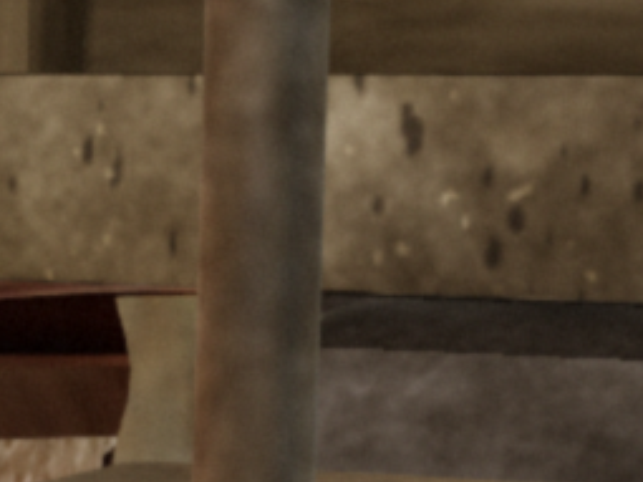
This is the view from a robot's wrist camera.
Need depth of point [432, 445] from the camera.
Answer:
283 mm
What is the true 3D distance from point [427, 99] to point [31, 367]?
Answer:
215 mm
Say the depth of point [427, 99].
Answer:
292 mm
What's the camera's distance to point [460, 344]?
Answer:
295 mm
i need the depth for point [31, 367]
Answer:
483 mm
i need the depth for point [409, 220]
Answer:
293 mm
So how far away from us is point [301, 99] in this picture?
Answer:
159 mm
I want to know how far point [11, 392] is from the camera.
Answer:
480 mm
